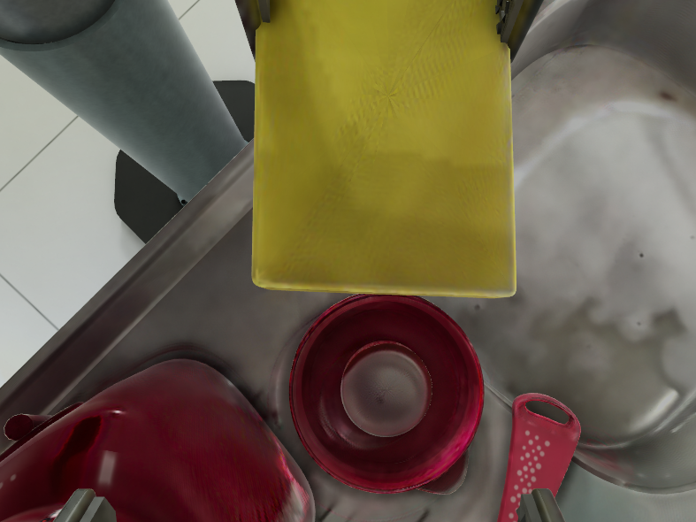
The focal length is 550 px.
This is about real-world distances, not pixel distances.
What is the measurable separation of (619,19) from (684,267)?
0.236 m

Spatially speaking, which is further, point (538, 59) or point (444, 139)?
point (538, 59)

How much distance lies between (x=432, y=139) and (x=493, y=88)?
2.4cm

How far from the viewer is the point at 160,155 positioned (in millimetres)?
814

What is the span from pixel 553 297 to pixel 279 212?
1.347 ft

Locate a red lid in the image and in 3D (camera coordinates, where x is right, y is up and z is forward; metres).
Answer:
(413,370), at (0.044, -0.072, 0.367)

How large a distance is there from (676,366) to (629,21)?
12.48 inches

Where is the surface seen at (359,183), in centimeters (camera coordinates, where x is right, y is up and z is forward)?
(0.3, 2.1, 14.9)

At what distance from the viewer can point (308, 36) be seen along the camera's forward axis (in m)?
0.149

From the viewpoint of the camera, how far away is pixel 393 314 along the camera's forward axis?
0.401 meters

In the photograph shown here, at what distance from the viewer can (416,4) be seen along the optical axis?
0.154 m

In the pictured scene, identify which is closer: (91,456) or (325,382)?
(91,456)

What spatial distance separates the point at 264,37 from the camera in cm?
14.8

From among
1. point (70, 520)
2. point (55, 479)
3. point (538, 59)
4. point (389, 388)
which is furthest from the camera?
point (538, 59)

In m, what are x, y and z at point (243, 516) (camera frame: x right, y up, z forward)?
(-0.052, -0.128, 0.286)

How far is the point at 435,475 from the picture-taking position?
0.356 meters

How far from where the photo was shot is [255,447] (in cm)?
35.2

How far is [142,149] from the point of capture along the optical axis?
2.580 feet
